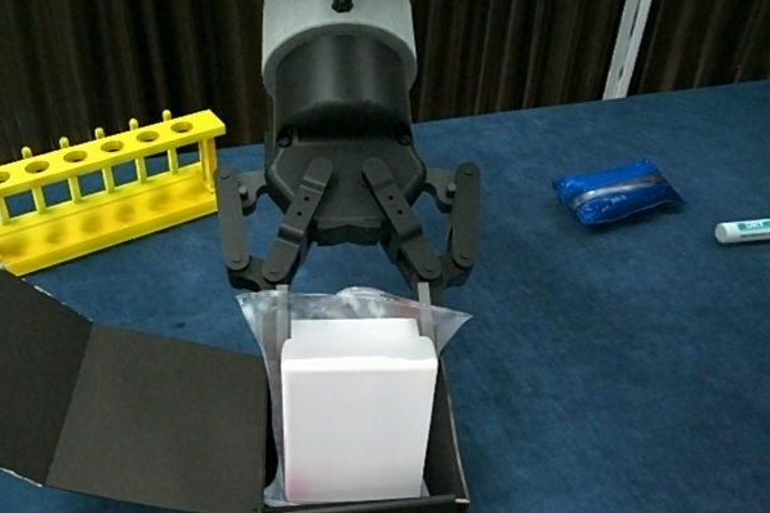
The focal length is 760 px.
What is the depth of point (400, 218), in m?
0.366
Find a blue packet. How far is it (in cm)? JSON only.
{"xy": [641, 187], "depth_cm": 67.7}
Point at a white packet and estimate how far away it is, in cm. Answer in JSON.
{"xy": [338, 346], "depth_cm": 33.0}
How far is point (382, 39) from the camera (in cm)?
40.4
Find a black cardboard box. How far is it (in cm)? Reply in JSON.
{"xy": [213, 419], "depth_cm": 40.0}
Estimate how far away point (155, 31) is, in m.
0.861
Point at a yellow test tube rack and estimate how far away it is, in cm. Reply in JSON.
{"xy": [181, 196], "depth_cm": 71.0}
